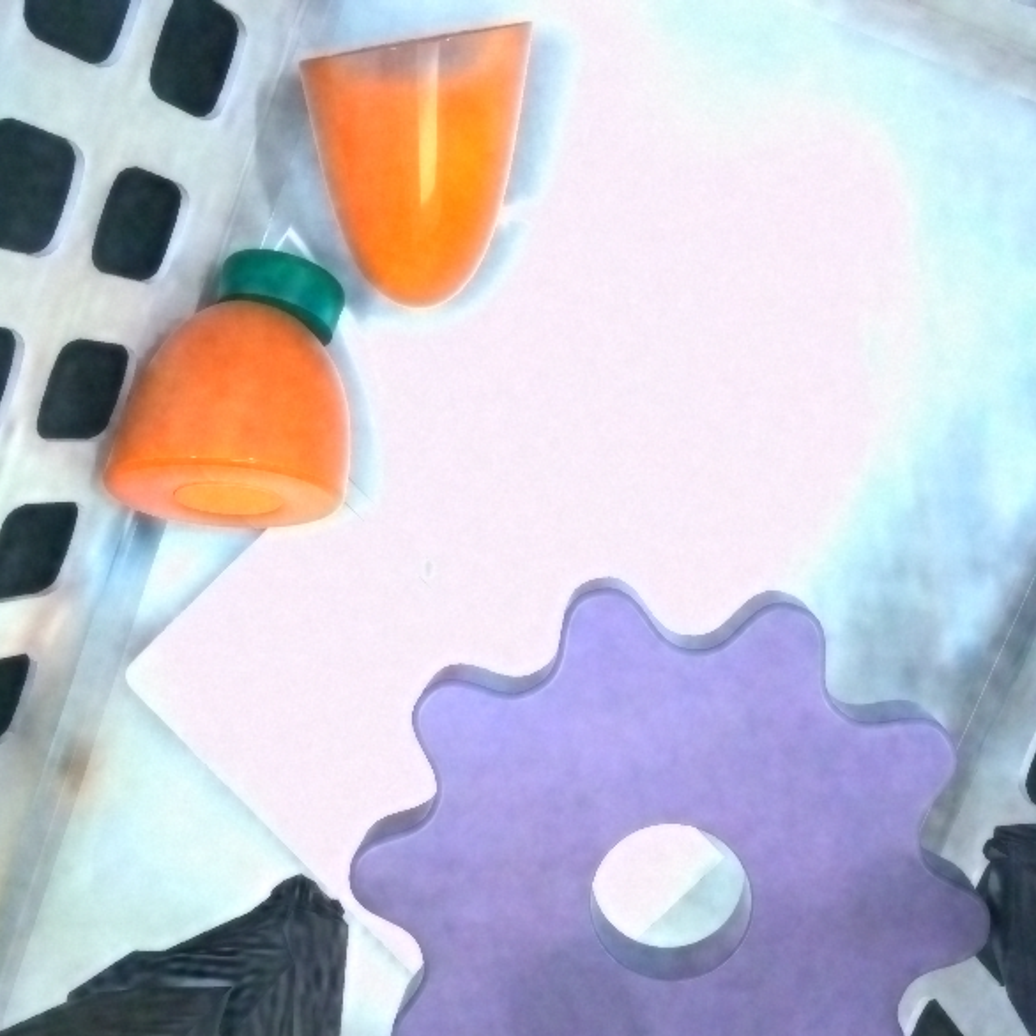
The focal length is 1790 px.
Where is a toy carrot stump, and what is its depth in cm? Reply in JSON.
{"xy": [257, 441], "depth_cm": 25.8}
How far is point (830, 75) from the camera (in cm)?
27.9
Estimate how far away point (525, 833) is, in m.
0.146
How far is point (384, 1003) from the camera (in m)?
0.309
